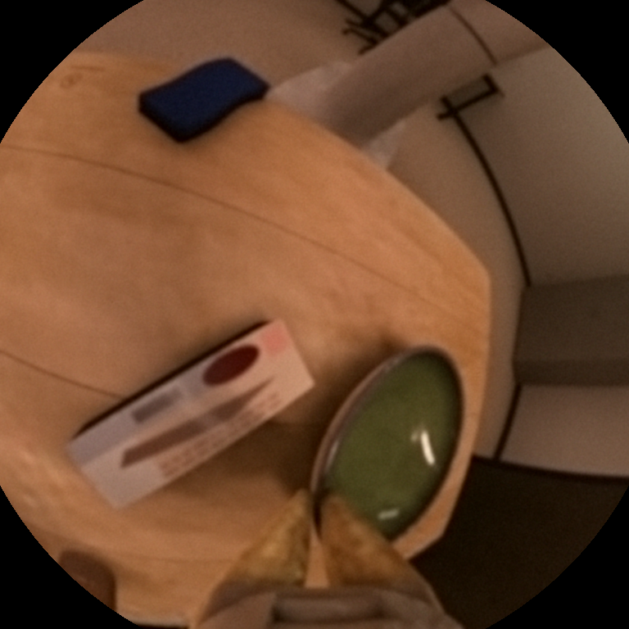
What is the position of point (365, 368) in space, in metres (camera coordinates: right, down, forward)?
(0.048, 0.050, 0.225)

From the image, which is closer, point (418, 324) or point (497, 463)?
point (418, 324)

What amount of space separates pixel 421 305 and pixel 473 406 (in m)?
0.259

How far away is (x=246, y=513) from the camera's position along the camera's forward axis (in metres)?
0.152

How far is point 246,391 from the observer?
126 millimetres

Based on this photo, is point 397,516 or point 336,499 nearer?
point 336,499

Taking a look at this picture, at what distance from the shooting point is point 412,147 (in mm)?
1189

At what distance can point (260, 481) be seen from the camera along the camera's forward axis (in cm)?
16.2

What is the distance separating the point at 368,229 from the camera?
0.242 metres

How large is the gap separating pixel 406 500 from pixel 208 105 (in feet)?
1.404

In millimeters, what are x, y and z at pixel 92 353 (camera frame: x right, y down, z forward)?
(-141, 25, 110)

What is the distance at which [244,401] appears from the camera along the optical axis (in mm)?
125

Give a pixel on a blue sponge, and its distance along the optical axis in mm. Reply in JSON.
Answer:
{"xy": [187, 117], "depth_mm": 126}

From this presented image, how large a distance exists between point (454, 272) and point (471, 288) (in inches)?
2.85

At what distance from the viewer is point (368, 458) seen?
20.3 cm

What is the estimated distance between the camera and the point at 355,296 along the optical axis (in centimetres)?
22.4

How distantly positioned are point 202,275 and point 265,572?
16.9cm

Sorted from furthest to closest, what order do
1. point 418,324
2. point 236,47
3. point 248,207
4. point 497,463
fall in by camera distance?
point 236,47, point 497,463, point 418,324, point 248,207
